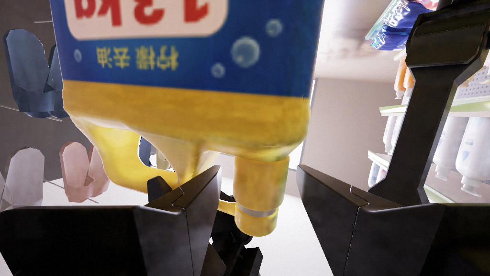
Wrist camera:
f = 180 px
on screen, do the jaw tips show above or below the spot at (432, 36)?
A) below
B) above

A

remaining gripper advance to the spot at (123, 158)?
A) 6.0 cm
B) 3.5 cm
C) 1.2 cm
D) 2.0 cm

B

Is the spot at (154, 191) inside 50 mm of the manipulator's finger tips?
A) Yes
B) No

B

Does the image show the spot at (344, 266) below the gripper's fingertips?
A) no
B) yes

B

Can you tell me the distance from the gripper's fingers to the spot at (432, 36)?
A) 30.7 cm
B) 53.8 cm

A

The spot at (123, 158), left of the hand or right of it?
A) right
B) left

B

